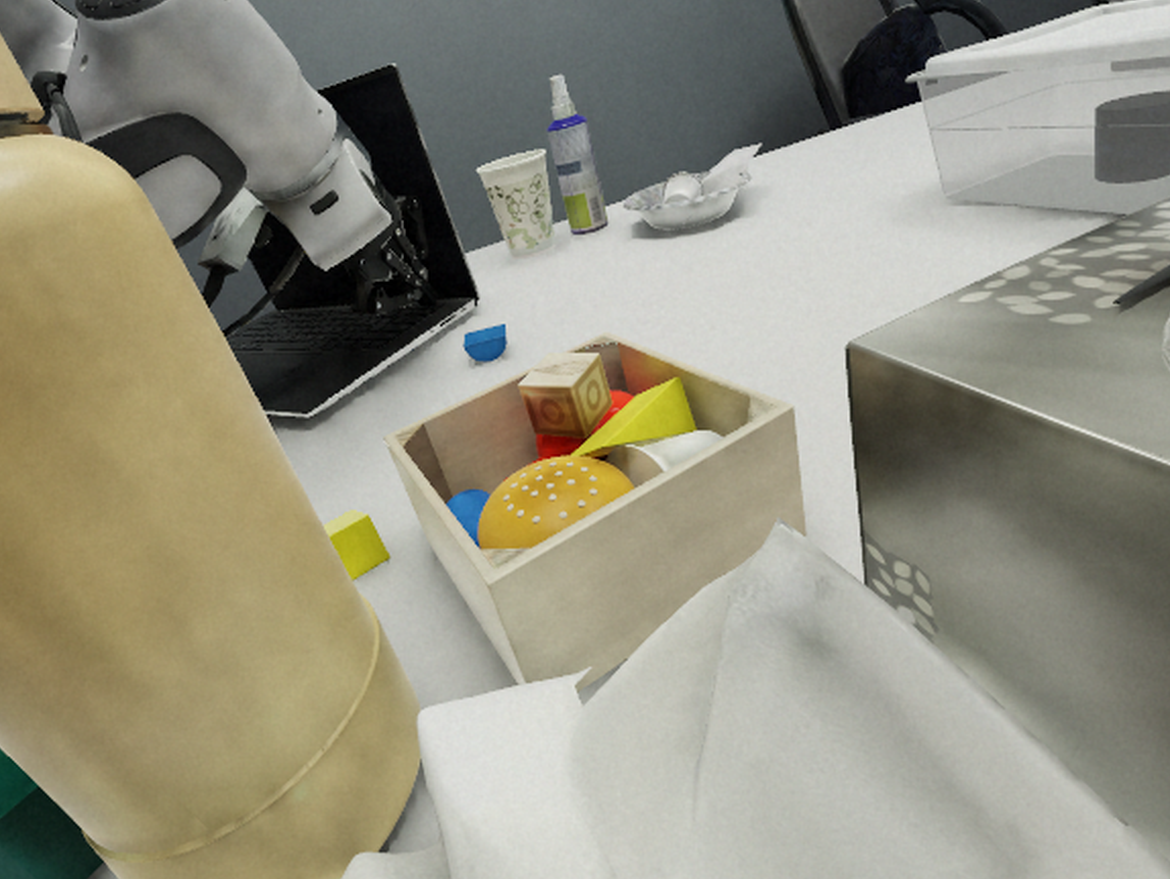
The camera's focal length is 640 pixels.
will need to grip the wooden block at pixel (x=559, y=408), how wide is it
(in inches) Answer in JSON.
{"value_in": 1.6}
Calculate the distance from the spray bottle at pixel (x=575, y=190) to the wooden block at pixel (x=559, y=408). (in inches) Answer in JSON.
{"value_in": 23.0}
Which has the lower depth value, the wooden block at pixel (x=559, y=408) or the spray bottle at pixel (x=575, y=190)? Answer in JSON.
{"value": "wooden block"}
